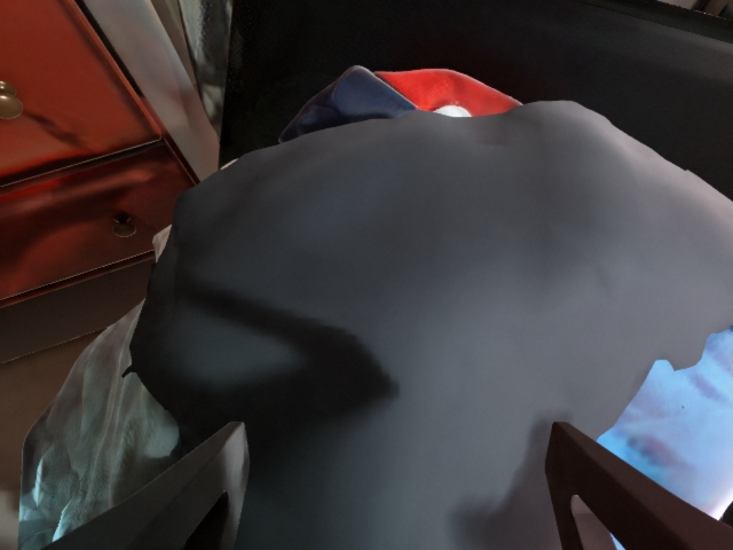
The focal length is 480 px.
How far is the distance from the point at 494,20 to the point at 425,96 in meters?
0.110

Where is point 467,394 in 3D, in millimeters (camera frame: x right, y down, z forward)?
(32, 38, 151)

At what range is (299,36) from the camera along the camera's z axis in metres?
0.537

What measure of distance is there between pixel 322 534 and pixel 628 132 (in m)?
0.491

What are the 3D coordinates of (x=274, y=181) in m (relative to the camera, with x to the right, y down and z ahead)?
(-0.044, -0.044, 0.228)

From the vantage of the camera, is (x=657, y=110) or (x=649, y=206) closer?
(x=649, y=206)

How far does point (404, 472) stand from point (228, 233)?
0.129 m

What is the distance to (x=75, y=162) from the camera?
53.5cm

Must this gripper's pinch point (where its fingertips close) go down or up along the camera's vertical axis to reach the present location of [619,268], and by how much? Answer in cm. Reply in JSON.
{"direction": "up", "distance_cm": 4.1}

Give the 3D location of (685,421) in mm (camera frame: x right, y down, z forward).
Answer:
(121, 55, 181)

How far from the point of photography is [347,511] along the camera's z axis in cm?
14.6

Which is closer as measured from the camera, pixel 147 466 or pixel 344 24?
pixel 147 466

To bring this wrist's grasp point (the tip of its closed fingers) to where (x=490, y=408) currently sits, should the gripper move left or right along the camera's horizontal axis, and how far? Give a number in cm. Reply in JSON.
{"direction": "right", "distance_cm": 3.3}

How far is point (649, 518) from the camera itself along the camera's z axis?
6.8 centimetres

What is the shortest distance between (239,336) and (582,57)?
0.444 m

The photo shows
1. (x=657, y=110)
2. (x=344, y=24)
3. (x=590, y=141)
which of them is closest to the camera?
(x=590, y=141)

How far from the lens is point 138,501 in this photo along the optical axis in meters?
0.074

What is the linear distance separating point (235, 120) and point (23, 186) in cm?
25.0

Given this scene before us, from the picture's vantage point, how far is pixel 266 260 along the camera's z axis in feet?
0.629

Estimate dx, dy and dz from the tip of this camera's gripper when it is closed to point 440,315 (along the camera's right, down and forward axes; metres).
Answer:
(0.018, -0.025, 0.046)

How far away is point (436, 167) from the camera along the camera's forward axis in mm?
217

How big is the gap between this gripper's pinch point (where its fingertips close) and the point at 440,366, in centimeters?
4.4

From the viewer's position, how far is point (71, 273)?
721 mm

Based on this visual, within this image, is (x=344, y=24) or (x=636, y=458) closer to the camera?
(x=636, y=458)

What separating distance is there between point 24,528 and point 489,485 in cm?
49.5

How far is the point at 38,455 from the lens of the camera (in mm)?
469

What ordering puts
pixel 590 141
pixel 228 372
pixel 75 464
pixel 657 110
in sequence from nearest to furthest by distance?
pixel 228 372 → pixel 590 141 → pixel 75 464 → pixel 657 110
